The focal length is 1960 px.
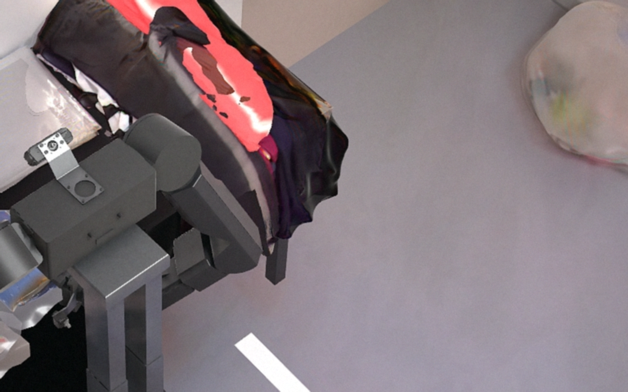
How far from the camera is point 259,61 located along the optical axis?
4.657m

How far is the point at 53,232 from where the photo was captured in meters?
3.559

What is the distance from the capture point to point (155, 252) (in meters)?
3.688

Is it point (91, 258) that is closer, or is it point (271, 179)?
point (91, 258)

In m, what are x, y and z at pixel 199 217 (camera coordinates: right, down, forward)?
(-0.226, 0.043, 3.885)

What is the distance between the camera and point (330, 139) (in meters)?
4.696

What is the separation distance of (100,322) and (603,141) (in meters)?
2.146

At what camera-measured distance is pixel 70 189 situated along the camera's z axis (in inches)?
142.41

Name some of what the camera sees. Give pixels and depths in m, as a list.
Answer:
- red garment (245, 127): 4.511 m

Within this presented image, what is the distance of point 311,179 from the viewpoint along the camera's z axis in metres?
4.681

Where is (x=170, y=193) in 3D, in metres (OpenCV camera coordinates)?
(-0.279, -0.006, 3.809)

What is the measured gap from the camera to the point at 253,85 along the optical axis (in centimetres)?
457.1

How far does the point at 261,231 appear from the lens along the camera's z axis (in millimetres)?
4604

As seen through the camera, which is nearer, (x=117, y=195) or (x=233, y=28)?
(x=117, y=195)

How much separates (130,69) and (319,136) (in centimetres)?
47.3

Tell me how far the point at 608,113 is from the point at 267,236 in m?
1.247

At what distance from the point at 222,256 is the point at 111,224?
401 millimetres
